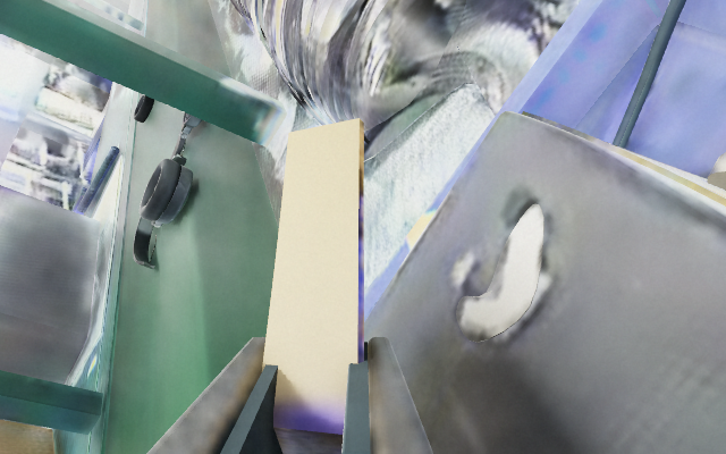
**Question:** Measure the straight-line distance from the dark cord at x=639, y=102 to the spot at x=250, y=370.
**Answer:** 23.8 centimetres

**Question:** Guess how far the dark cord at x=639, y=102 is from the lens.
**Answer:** 26.4 centimetres

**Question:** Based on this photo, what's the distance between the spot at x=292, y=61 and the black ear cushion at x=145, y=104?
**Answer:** 110.8 centimetres

